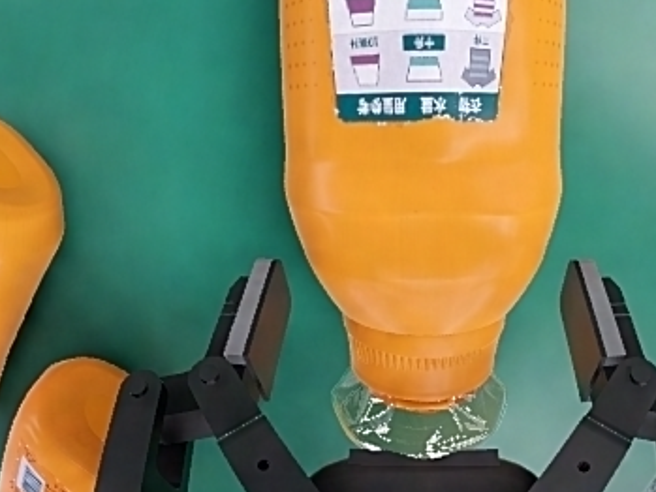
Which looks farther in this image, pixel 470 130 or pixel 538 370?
pixel 538 370

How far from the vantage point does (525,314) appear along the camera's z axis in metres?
0.189

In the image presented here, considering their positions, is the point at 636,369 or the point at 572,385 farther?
the point at 572,385

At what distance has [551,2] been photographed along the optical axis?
109mm

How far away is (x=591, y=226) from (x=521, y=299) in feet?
0.134

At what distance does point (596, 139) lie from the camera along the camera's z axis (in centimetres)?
16.4

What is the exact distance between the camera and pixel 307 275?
0.204 meters

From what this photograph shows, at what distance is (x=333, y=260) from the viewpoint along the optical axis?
5.00 inches

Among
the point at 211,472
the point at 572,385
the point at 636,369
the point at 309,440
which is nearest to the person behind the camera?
the point at 636,369

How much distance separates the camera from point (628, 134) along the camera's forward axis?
6.31 inches

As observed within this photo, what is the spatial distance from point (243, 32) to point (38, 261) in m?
0.134

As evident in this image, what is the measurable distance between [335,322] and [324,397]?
1.55 inches

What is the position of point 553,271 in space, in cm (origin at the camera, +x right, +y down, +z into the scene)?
(8.9, 1.1, 18.2)

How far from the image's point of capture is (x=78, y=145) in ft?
0.698

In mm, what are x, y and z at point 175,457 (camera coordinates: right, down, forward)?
(-42, 56, 120)

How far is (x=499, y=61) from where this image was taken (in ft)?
0.365

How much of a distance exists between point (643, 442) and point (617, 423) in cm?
15.2
